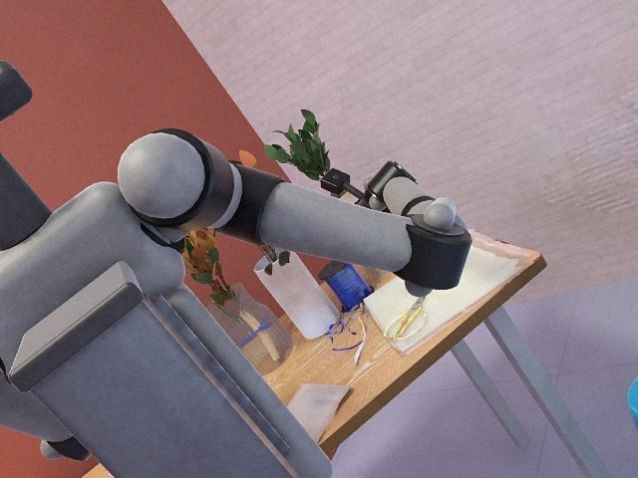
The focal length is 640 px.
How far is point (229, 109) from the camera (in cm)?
243.7
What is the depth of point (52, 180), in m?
1.833
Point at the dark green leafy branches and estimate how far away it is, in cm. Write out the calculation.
Pixel: (311, 160)
Edge pixels: (293, 165), (315, 119)
Size in pixels = sqrt((315 - 293)^2 + (165 - 119)^2) = 51 px
Real size: about 12.0 cm
Distance = focal length * real size / size in pixels = 640 * 12.0 / 51 = 150.6 cm
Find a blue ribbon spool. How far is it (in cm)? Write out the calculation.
Pixel: (343, 287)
Edge pixels: (334, 293), (357, 272)
Size in pixels = sqrt((357 - 334)^2 + (293 - 272)^2) = 31 px
Real size: about 7.0 cm
Distance = focal length * real size / size in pixels = 640 * 7.0 / 31 = 144.5 cm
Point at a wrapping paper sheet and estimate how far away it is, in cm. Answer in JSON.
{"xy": [528, 255], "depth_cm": 116.6}
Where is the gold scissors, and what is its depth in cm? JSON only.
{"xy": [403, 327], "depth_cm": 121.3}
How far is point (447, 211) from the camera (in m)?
0.727
